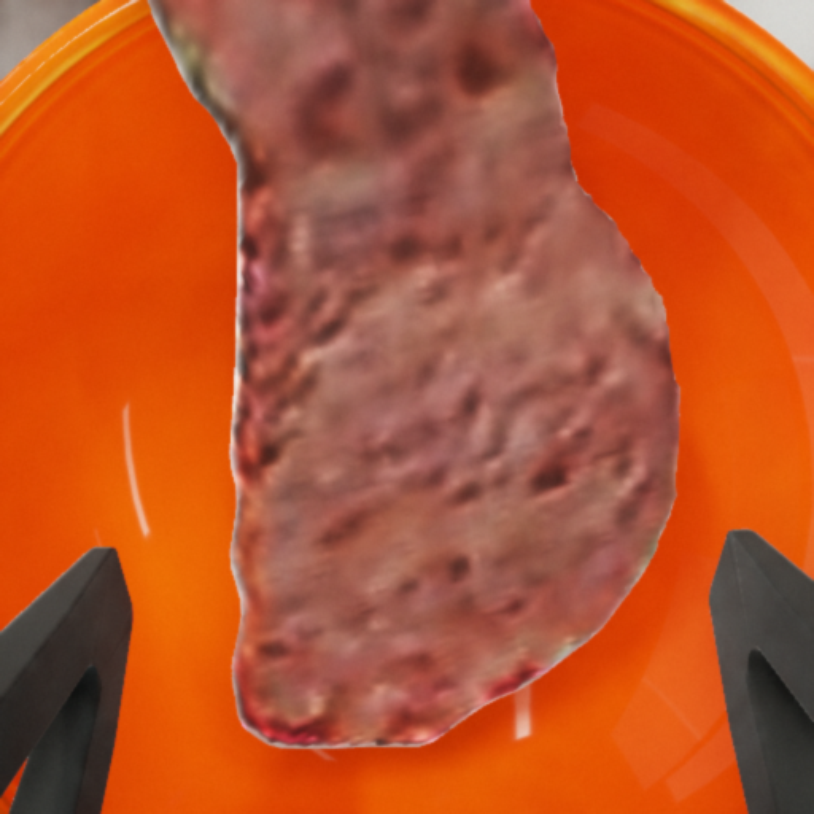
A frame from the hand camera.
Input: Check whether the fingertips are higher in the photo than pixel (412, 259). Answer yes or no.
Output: No
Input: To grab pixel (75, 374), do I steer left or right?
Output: Left
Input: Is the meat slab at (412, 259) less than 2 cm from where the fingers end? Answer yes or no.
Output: No
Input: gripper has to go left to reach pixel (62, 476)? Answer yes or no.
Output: Yes
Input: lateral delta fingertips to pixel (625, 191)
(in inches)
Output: 1.3 in right
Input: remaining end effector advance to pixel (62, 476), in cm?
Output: Approximately 3.2 cm
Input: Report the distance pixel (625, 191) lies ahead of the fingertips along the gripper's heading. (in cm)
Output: Approximately 5.7 cm
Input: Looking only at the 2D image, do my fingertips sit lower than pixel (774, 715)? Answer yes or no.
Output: No
